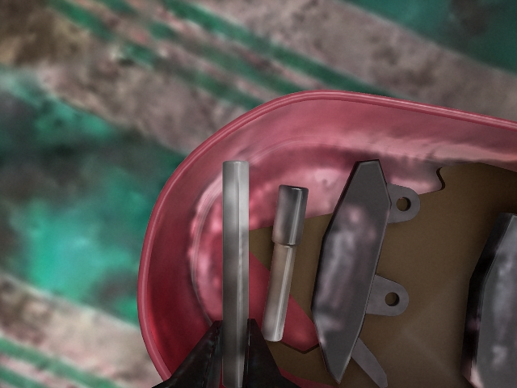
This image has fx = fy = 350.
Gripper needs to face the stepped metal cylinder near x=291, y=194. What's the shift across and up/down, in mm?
19 mm to the right, then 25 mm up.
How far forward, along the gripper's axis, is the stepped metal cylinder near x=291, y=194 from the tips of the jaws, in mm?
~46 mm.
